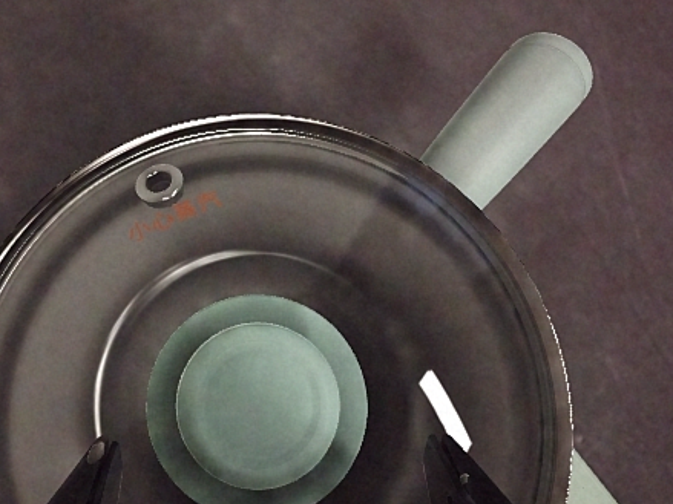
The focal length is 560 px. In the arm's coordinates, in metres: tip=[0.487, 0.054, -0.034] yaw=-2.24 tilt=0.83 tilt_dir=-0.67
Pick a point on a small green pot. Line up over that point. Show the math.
Small green pot: pixel (534, 89)
Spot straight below the gripper: (270, 453)
Gap right in the picture: about 0.088 m
Gap up in the picture: about 0.111 m
Picture right, in the arm's axes = (cos(yaw), sin(yaw)) = (cos(-2.24), sin(-2.24)) = (-0.620, -0.784)
Picture up, in the arm's axes = (-sin(yaw), cos(yaw)) = (0.784, -0.620)
Move = gap right * picture right + gap up * picture up = 0.088 * (-0.620, -0.784) + 0.111 * (0.784, -0.620) = (0.032, -0.138) m
Target = tip + move = (0.487, 0.054) + (0.032, -0.138) = (0.519, -0.084) m
Distance to move = sqrt(0.032^2 + (-0.138)^2) = 0.142 m
Lined up before moving (within 0.02 m)? 0.142 >= 0.02, so no
